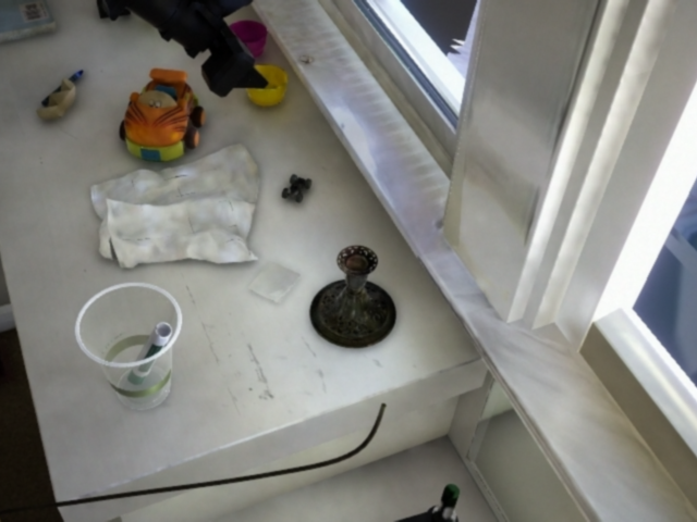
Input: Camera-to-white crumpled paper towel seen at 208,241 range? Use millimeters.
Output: approximately 957 mm
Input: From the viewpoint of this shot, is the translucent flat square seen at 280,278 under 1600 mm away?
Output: yes
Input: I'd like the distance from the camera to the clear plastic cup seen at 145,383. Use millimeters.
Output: approximately 783 mm
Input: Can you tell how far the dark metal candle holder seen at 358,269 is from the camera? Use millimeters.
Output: approximately 879 mm
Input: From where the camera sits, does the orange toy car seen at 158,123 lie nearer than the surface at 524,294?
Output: no
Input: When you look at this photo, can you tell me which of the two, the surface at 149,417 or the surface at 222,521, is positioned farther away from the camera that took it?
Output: the surface at 222,521
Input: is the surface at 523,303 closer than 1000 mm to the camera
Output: yes
